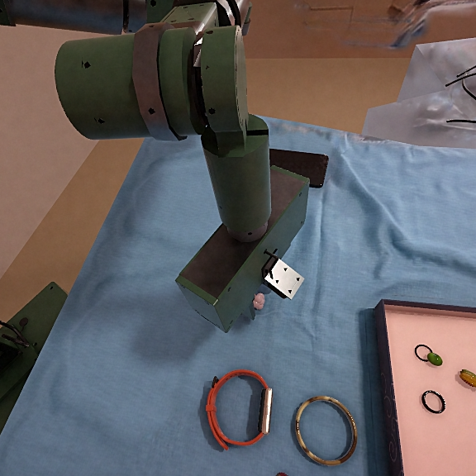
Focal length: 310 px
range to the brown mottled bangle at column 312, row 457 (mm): 310
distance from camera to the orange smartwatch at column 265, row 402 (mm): 329
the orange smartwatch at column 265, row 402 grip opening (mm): 71
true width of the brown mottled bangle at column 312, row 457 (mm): 61
